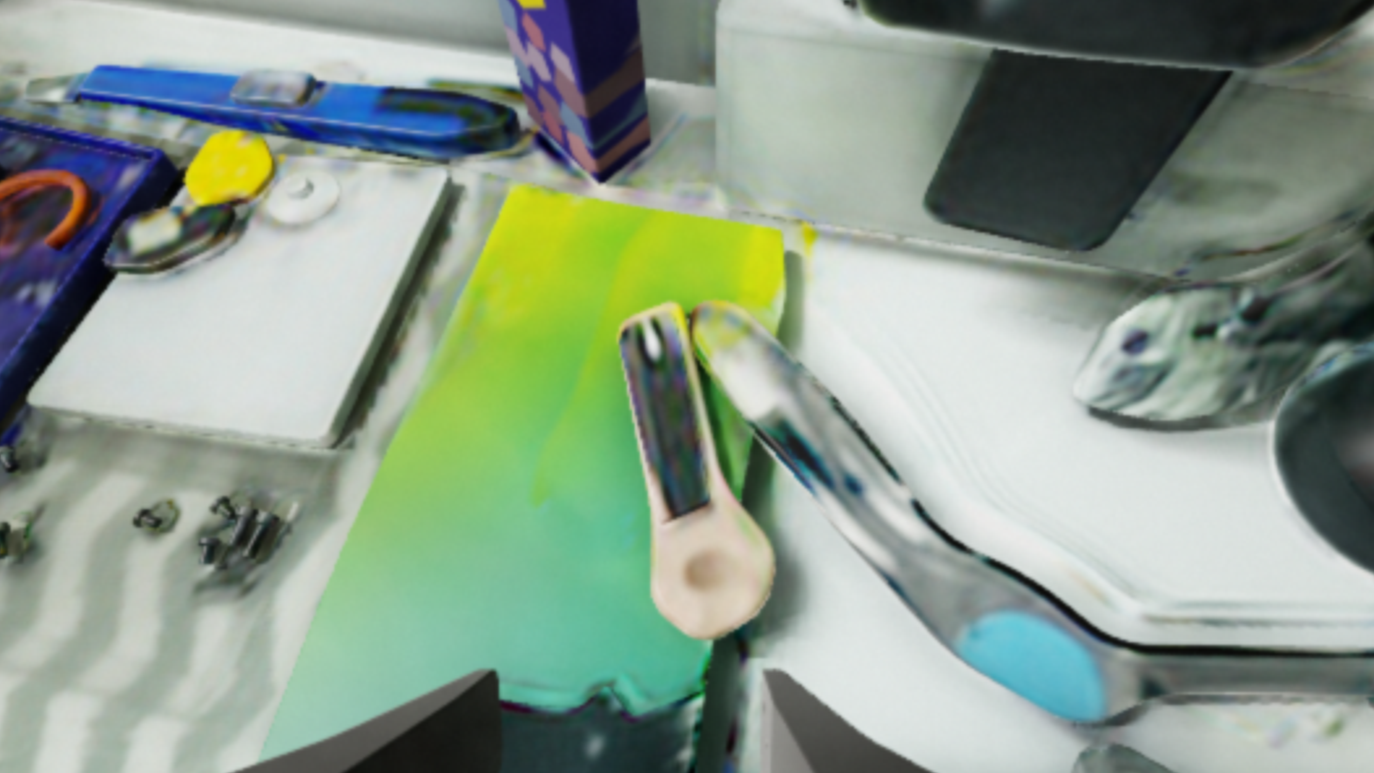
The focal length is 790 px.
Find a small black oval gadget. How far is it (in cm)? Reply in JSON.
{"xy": [205, 223], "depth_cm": 19.0}
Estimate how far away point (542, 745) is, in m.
0.140
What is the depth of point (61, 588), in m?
0.159
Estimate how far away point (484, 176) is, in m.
0.211
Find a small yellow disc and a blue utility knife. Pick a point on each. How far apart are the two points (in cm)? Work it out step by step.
Small yellow disc: pixel (236, 163), depth ≈ 20.2 cm
Blue utility knife: pixel (330, 121), depth ≈ 21.8 cm
Difference across the image ≈ 2.3 cm
Depth difference = 21.8 - 20.2 = 1.6 cm
Total distance = √(difference across the image² + depth difference²) = √(2.3² + 1.6²) = 2.8 cm
